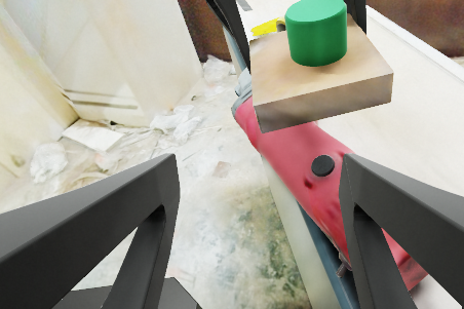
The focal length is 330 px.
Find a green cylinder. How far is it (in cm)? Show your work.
Pixel: (314, 35)
Opposite edges: (286, 32), (346, 30)
Size in pixels = √((346 - 286)² + (32 - 30)²) = 60 px
Physical size ≈ 2.9 cm
Distance = focal length × physical size / size in pixels = 330 × 2.9 / 60 = 15.9 cm
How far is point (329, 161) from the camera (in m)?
0.236
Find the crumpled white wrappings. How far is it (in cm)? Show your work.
Pixel: (157, 125)
Opposite edges: (151, 129), (194, 108)
Size in pixels = √((194 - 151)² + (129 - 108)²) = 48 px
Physical size ≈ 23.4 cm
Distance = focal length × physical size / size in pixels = 330 × 23.4 / 48 = 160.9 cm
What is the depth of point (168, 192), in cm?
8.3
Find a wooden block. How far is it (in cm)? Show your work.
Pixel: (361, 69)
Opposite edges: (251, 87), (381, 54)
Size in pixels = √((381 - 251)² + (87 - 54)²) = 134 px
Physical size ≈ 6.6 cm
Distance = focal length × physical size / size in pixels = 330 × 6.6 / 134 = 16.3 cm
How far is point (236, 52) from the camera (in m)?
0.619
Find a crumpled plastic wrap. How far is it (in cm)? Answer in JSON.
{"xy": [52, 155], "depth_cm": 153.5}
